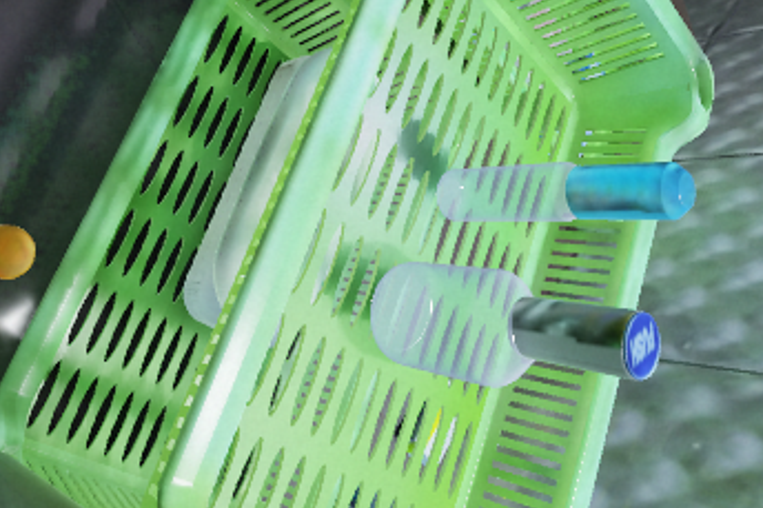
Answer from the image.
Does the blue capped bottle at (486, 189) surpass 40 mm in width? No.
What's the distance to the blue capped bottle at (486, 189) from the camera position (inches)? Around 10.8 in.
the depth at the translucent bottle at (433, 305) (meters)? Around 0.245 m.
